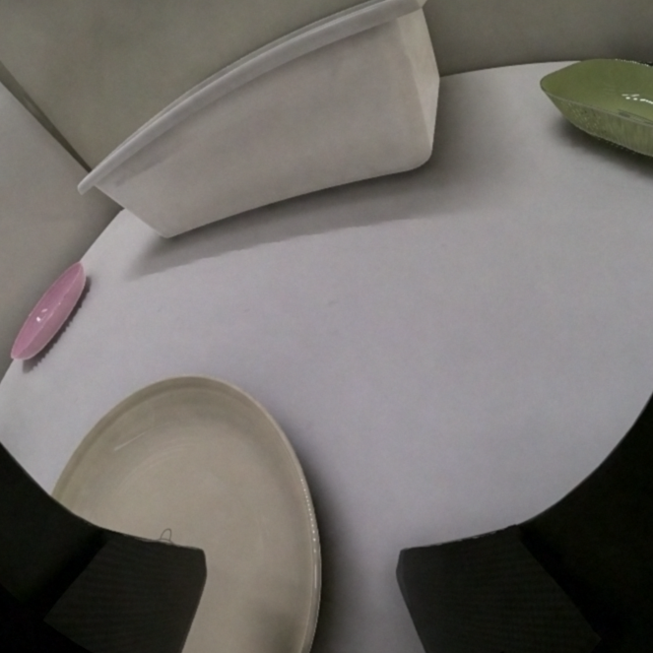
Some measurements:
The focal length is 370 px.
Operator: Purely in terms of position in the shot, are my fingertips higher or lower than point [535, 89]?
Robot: lower
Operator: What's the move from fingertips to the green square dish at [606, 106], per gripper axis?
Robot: 0.26 m to the right / 0.25 m up / 0.13 m forward
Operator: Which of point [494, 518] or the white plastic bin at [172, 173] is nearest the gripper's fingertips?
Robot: point [494, 518]
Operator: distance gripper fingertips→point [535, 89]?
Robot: 0.43 m
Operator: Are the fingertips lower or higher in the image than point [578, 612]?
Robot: higher
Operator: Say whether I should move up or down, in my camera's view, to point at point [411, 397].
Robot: up
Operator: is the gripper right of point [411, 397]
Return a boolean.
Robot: false
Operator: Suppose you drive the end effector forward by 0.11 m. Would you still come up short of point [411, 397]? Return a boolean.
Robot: false
